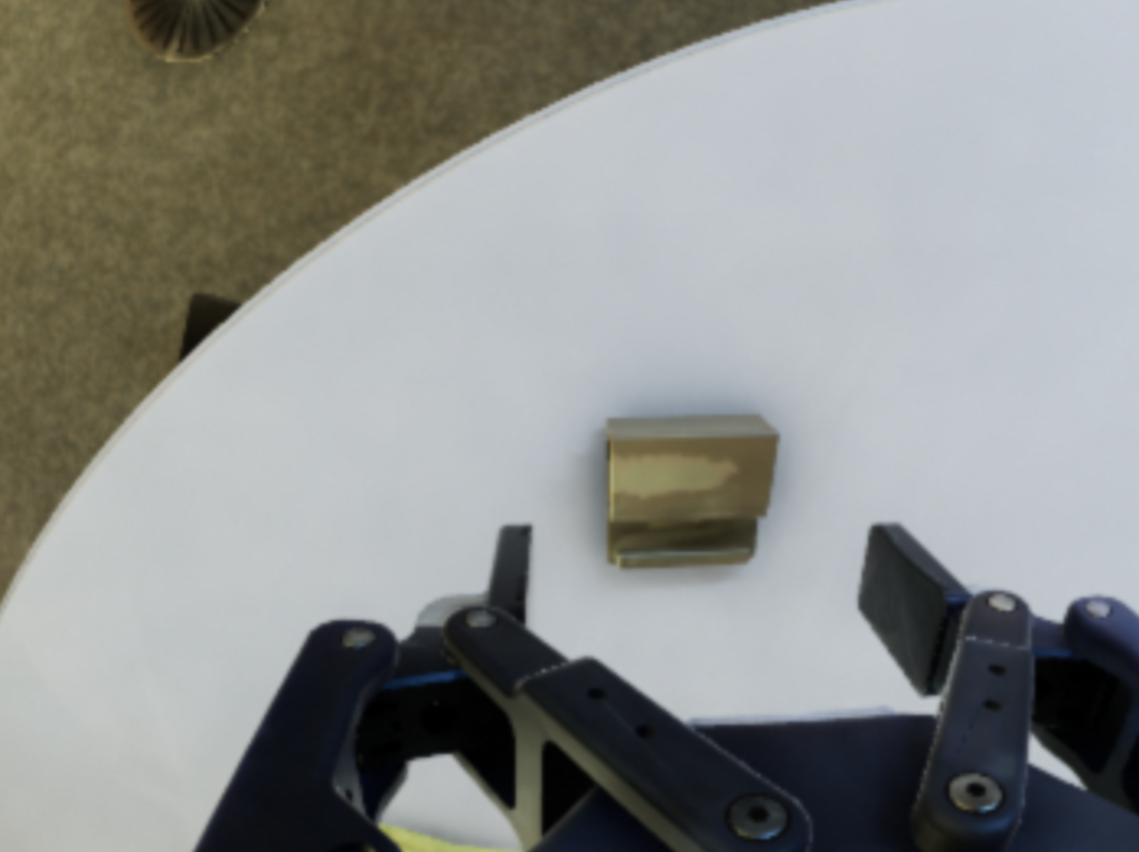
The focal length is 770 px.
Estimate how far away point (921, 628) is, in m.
0.13
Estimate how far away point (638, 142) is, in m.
0.19
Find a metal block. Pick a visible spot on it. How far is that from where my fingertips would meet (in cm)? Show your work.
Where the fingertips would meet: at (698, 547), depth ≈ 16.6 cm
Metal block: at (719, 497), depth ≈ 19.5 cm
Forward = object depth − fingertip depth = 19.5 − 16.6 = 2.9 cm
Right of the fingertips ≈ 1.2 cm
Down from the fingertips ≈ -0.8 cm
Distance = √(forward² + right² + down²) = √(2.9² + 1.2² + (-0.8)²) = 3.2 cm
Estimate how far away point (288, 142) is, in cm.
86.6
